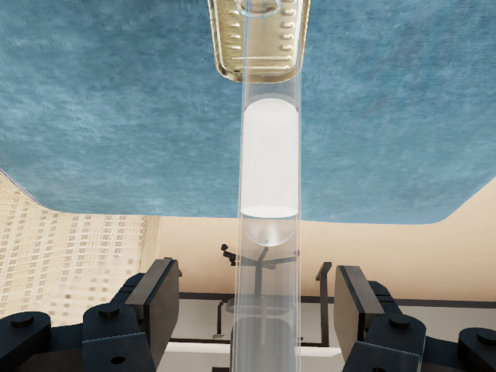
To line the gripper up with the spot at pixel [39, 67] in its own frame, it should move 9 in to the left and 3 in up.
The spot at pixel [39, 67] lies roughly 15 in from the fingertips.
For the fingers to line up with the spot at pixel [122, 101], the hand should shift 6 in to the left.
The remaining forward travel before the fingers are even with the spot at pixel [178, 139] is 17 in.
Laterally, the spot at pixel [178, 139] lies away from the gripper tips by 4 in to the left.
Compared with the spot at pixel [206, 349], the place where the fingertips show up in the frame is higher.
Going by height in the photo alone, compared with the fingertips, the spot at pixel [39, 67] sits higher.
